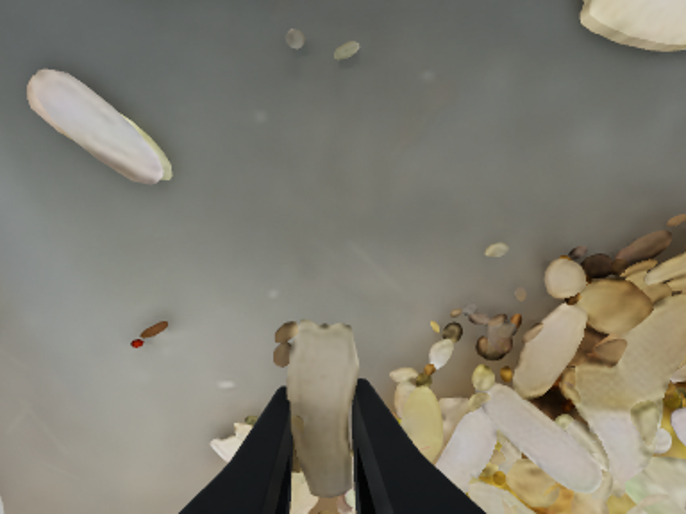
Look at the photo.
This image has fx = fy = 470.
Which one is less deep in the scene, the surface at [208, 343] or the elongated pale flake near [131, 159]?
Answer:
That's the elongated pale flake near [131, 159].
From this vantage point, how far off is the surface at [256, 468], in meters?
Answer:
That's 0.073 m.
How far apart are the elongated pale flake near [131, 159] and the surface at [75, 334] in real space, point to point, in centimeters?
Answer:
The distance is about 7.4 cm.
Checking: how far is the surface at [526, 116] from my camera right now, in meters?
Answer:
It's 0.136 m away.
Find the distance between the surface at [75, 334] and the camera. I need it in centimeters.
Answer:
The depth is 16.7 cm.
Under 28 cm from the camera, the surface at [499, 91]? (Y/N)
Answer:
Y.
